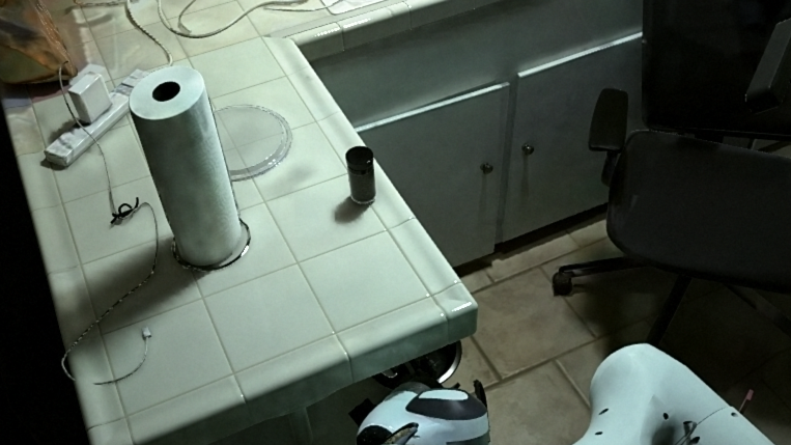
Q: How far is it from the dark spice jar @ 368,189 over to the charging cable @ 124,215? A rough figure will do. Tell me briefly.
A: roughly 0.4 m
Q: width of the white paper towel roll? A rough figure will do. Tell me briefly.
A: The white paper towel roll: about 0.1 m.
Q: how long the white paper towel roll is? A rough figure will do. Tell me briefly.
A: My estimate is 0.3 m.
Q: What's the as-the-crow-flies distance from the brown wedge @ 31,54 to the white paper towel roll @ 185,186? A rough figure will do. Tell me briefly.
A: About 0.6 m.
